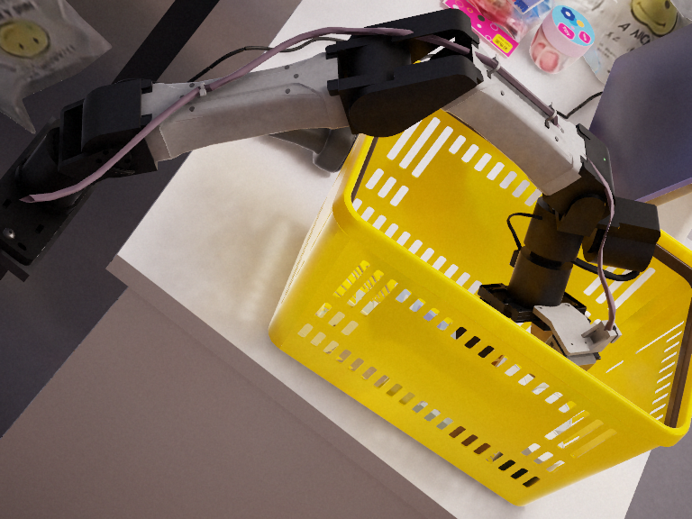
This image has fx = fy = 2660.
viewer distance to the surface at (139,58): 326 cm
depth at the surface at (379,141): 279 cm
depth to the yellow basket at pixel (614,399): 259 cm
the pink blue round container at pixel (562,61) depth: 326 cm
